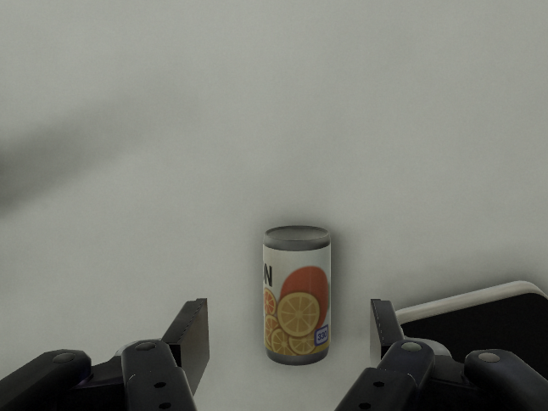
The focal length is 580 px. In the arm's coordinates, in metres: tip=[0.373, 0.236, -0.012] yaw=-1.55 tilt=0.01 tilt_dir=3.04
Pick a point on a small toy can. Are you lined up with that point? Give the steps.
Small toy can: at (300, 297)
Spot straight below the gripper: (295, 295)
Error right in the picture: about 0.002 m
Error up in the picture: about 0.000 m
Picture right, in the arm's axes = (cos(yaw), sin(yaw)) = (cos(-1.55), sin(-1.55)) = (0.021, -1.000)
Picture up, in the arm's axes = (-sin(yaw), cos(yaw)) = (1.000, 0.021)
Move = error right * picture right + error up * picture up = 0.002 * (0.021, -1.000) + 0.000 * (1.000, 0.021) = (0.000, -0.002) m
Target = tip + move = (0.373, 0.236) + (0.000, -0.002) = (0.373, 0.234) m
Distance to move = sqrt(0.000^2 + (-0.002)^2) = 0.002 m
Lined up (within 0.02 m)? 0.002 < 0.02, so yes
